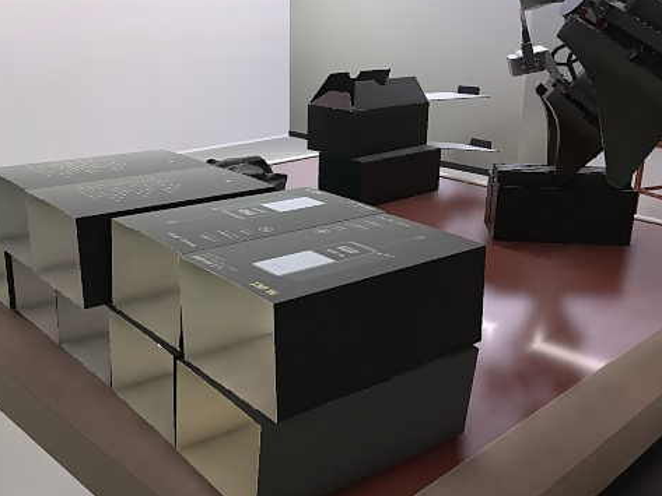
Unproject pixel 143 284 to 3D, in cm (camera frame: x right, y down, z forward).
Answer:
(-14.6, 2.8, 59.1)

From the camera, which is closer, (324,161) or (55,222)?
(55,222)

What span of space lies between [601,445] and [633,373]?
0.107 meters

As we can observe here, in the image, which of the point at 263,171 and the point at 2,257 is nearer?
the point at 2,257

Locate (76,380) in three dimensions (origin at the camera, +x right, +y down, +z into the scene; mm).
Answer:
(-208, 108, 616)

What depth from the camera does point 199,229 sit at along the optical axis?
0.530 m

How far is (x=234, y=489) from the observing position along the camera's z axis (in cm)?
48.2

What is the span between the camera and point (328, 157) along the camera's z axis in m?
1.160

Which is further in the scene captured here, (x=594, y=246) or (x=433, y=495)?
(x=594, y=246)

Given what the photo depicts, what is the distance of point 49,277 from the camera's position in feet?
2.070

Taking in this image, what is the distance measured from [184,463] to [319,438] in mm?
112

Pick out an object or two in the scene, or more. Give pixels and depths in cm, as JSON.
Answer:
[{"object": "black rectangular box", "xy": [573, 218], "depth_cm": 98.4}, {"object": "printed black carton", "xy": [137, 245], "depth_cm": 57.5}]

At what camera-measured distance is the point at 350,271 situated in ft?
1.507

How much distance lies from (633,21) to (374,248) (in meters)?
0.244

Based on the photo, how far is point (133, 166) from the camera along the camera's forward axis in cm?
71.8

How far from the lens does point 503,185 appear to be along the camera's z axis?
1001 millimetres

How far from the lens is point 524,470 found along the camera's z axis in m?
0.521

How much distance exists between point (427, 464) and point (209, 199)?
27.3 cm
